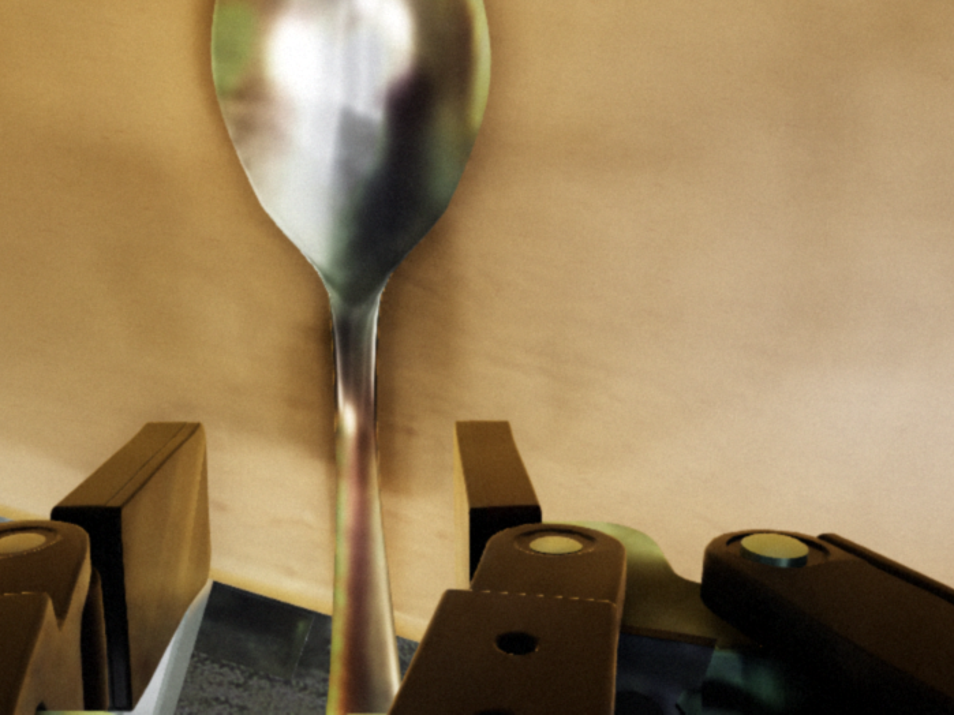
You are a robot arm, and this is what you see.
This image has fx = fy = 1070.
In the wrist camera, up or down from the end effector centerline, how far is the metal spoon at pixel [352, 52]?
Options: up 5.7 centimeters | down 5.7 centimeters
up 5.7 centimeters
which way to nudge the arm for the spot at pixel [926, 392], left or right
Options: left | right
right
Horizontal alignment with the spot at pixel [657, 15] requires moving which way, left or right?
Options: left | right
right
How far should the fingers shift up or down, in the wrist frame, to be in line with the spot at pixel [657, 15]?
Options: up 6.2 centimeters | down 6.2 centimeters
up 6.2 centimeters
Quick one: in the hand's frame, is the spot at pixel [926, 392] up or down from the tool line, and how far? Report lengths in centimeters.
up 1.0 centimeters
